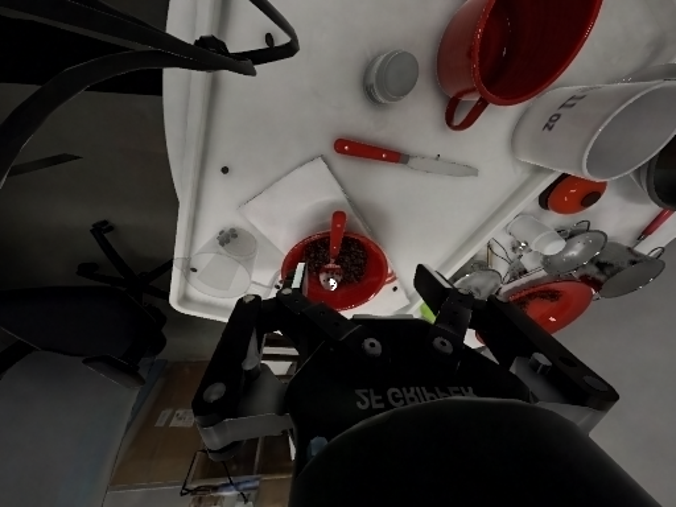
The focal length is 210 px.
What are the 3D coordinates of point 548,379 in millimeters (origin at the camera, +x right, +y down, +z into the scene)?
(79, 47, 77)

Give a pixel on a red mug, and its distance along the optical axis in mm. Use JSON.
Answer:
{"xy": [534, 54], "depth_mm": 192}

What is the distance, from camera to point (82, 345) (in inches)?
36.14

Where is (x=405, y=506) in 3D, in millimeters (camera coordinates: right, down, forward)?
(10, 35, 29)

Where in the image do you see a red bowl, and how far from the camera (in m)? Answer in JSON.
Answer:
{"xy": [336, 300], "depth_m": 0.370}

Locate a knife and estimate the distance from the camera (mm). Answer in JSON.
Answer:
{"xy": [454, 172], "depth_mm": 291}

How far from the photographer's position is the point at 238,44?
0.665 ft

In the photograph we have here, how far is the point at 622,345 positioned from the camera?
0.55 meters

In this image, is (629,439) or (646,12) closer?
(646,12)

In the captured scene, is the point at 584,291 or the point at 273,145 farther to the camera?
the point at 584,291

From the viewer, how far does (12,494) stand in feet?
2.29

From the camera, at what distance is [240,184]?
0.28m

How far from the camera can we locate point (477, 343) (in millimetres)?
605

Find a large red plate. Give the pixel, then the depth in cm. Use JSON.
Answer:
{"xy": [571, 296], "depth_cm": 47.6}

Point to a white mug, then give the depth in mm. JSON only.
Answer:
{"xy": [608, 114], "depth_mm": 180}

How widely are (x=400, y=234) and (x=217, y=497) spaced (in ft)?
6.02

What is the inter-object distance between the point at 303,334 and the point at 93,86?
2.035 feet

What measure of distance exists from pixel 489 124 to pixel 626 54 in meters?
0.15

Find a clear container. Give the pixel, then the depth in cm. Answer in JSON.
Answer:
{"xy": [214, 264], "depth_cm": 31.7}

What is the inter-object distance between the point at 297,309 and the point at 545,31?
313 mm

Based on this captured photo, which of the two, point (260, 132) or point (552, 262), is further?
point (552, 262)

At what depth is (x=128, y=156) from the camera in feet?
2.90

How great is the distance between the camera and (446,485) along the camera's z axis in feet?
0.10
